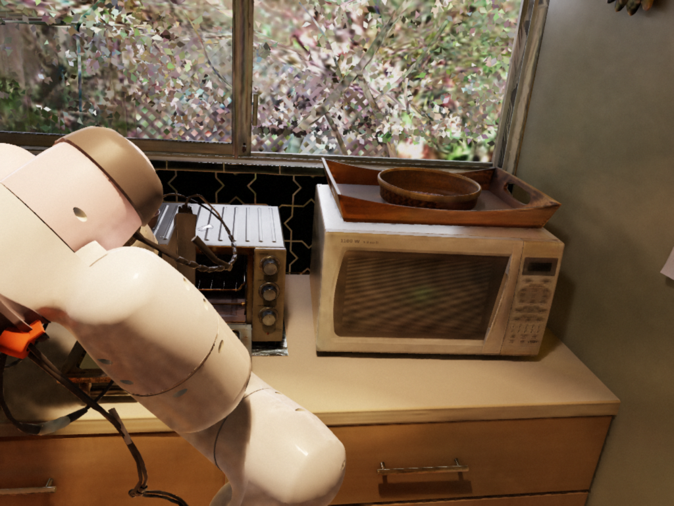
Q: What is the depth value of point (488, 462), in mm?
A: 1172
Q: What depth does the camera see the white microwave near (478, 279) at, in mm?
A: 1170
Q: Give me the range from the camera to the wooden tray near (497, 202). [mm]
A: 1401
